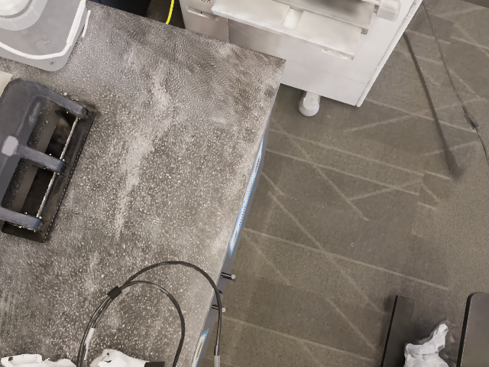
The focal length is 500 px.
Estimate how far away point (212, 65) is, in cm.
101.2
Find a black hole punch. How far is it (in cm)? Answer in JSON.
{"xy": [63, 135], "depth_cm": 90.8}
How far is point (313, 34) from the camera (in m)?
0.981
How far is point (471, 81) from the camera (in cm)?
201.6
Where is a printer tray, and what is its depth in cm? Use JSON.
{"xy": [341, 42], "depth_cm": 98.1}
